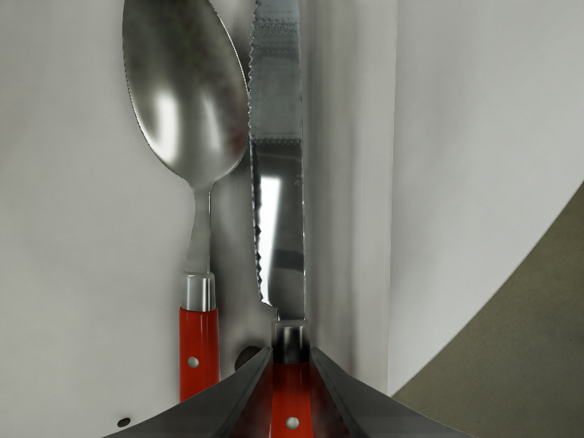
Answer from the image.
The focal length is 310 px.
Query: How much farther from the viewer is the surface at (6, 428) than the red handled spoon at (205, 83)? A rough figure will do.
Result: 3 centimeters
Query: Please report the distance between the lens and the surface at (378, 113). A rough figure will do.
Result: 9 centimeters
Query: Based on this photo, what's the distance between the red handled spoon at (205, 83) and the surface at (6, 428)? A rough figure will do.
Result: 16 centimeters
Query: Could you estimate how far the surface at (382, 353) is from the camera? A rough figure will do.
Result: 10 centimeters
Query: distance camera the surface at (286, 141)
A rough figure will do.
Result: 10 centimeters
Query: Give me the depth of the surface at (307, 258). A rough figure will do.
Result: 12 centimeters
Query: What distance separates the surface at (219, 144) from the camera? A rough figure will do.
Result: 11 centimeters
